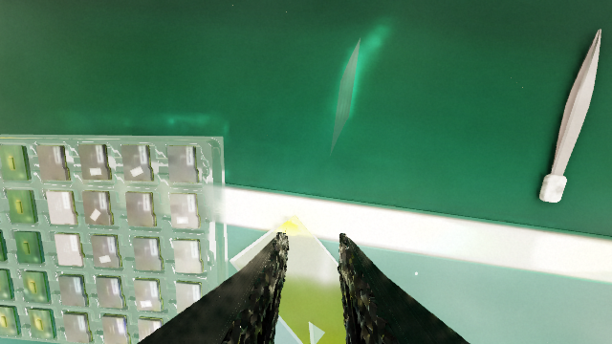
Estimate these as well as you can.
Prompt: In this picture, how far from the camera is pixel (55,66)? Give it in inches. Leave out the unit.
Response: 6.2

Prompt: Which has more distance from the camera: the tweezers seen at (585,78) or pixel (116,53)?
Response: pixel (116,53)

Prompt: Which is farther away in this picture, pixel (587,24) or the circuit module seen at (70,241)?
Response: circuit module seen at (70,241)

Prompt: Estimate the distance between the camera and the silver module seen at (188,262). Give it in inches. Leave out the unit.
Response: 6.2

